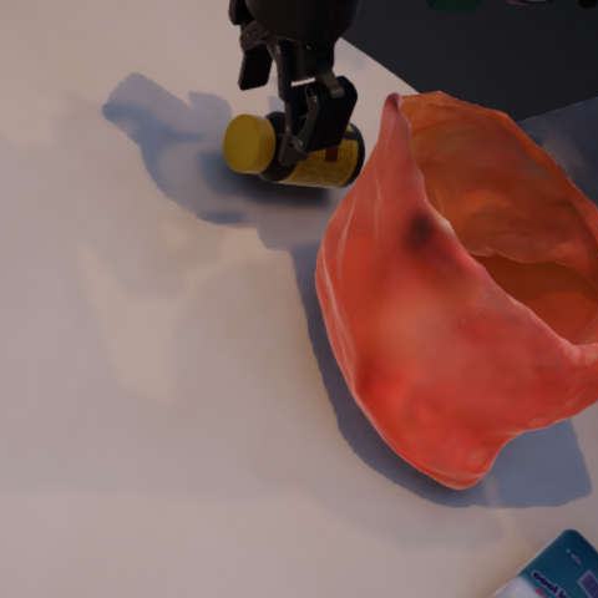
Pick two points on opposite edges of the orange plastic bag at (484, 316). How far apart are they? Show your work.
True size ≈ 21.1 cm
Edge pixels: (373, 149), (556, 423)
Size in pixels = √((556 − 373)² + (423 − 149)²) = 329 px
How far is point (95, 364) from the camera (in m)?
0.917
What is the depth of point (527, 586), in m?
0.953
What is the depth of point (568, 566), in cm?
98.7
